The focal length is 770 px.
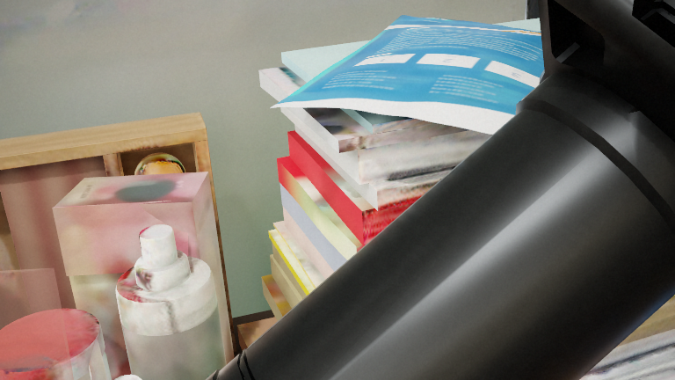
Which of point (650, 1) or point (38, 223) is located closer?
point (650, 1)

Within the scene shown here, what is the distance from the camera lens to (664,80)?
0.190 m

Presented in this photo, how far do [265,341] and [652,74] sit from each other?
0.132 metres

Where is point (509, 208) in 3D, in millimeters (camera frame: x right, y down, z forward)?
(48, 5, 216)

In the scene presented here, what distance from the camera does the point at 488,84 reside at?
1.274 ft

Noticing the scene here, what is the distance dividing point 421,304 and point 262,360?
5.1cm

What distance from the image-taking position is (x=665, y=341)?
1.676 feet

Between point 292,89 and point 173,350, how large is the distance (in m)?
0.175

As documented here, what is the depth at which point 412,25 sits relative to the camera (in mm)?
545

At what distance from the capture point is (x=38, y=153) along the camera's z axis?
54.3cm

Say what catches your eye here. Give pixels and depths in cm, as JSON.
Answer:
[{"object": "pale book", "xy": [349, 135], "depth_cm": 39.5}, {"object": "khaki book", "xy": [288, 285], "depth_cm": 54.2}, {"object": "blue plastic packet", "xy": [426, 52], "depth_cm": 43.7}]

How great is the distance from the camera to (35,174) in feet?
1.826

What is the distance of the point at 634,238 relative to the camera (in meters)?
0.211

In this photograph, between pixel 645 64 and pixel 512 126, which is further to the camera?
pixel 512 126

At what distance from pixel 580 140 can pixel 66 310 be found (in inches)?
15.72

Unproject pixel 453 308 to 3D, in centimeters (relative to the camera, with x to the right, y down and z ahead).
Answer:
(3.2, 3.2, 21.0)

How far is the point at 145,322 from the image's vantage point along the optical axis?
1.515ft

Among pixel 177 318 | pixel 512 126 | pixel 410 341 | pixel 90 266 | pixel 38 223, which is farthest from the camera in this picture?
pixel 38 223
